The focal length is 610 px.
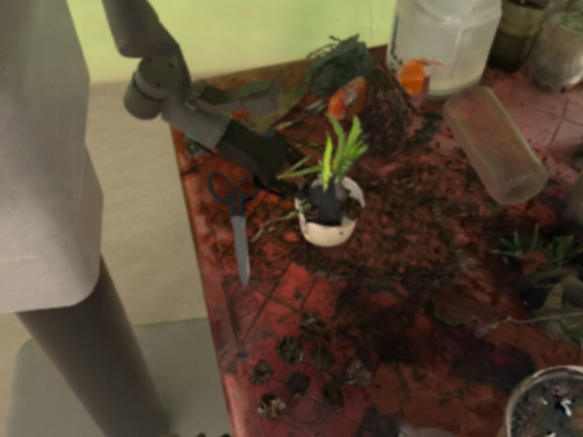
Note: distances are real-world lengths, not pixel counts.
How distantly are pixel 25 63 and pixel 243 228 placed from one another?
543 millimetres

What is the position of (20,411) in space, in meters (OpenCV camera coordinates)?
(-0.582, 0.413, 1.302)

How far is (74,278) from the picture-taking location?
64.1 centimetres

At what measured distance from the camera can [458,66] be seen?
1.049 m

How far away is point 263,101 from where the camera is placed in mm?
745

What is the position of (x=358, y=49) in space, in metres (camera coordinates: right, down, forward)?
(0.120, -0.305, 1.099)

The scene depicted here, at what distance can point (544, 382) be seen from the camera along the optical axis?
0.723 metres

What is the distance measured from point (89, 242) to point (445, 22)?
661 mm

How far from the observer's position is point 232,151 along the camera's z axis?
0.850 m

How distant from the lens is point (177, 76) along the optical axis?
804 mm

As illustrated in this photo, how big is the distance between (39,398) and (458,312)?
0.947 metres

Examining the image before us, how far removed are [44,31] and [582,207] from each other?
2.533 ft

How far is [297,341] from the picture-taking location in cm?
82.6

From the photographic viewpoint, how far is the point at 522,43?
1084 millimetres

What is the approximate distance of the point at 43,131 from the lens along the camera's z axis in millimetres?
453

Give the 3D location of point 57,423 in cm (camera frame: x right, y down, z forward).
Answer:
(-49.5, 43.2, 129.1)
